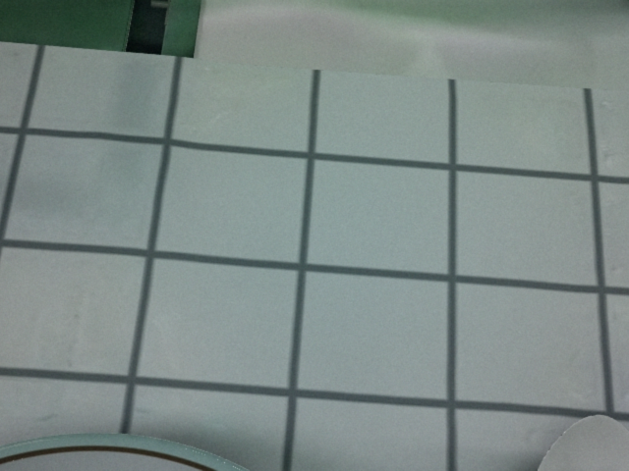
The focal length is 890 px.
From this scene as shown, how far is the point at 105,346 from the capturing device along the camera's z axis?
26.6 centimetres

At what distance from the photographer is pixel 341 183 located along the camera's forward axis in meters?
0.291

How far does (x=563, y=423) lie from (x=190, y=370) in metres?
0.112

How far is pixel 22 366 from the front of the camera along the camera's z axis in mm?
263

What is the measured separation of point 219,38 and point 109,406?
133 millimetres

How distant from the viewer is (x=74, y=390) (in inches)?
10.27

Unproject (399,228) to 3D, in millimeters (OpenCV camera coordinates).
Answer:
(27, -2, 285)

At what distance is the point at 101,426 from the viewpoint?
0.843ft

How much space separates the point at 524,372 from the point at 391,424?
4.4cm

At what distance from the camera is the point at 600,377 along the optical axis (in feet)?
0.876

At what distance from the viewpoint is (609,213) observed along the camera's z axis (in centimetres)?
28.9

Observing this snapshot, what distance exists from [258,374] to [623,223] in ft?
0.420

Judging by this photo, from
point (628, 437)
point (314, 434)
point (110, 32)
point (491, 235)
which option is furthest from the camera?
point (110, 32)

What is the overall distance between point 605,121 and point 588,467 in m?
0.122

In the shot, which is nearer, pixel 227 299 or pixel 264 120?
pixel 227 299

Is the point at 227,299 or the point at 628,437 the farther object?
the point at 227,299

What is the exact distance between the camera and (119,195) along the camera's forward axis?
0.284 metres

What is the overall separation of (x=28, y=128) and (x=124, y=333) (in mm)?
79

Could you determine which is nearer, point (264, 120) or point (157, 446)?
point (157, 446)

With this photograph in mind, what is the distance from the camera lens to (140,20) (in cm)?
31.4

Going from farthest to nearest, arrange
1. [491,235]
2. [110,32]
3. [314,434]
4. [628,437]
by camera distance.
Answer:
[110,32]
[491,235]
[314,434]
[628,437]

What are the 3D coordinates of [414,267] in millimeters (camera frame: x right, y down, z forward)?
(31, 10, 280)

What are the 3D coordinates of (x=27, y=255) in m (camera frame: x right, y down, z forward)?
(-0.089, 0.006, 0.276)
